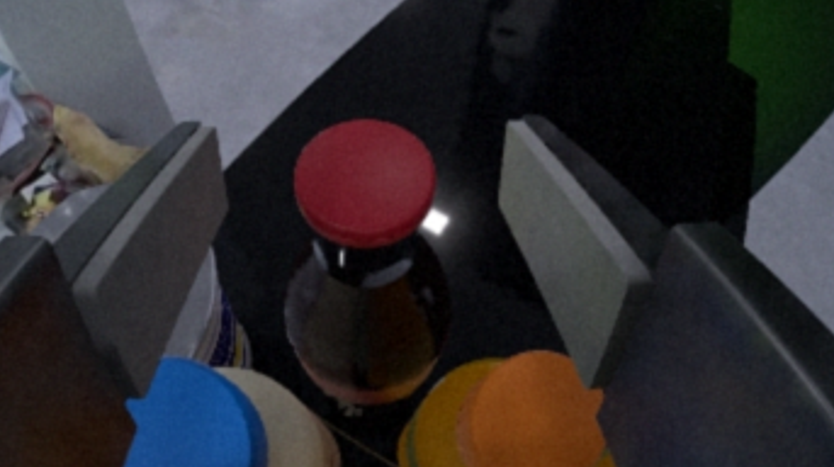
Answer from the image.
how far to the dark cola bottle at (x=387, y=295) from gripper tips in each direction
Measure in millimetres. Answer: right by 5, down by 37 and forward by 7
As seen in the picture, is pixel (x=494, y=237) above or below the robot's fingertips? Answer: below
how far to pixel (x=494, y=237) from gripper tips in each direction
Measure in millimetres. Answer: right by 78, down by 122 and forward by 163
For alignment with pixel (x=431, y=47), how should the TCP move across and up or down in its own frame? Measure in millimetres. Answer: right by 55 and down by 34
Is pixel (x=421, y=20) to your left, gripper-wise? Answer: no
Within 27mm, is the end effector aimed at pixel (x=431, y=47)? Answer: no
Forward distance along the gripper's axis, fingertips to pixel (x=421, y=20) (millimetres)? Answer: 348
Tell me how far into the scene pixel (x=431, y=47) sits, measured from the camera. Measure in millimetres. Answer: 384
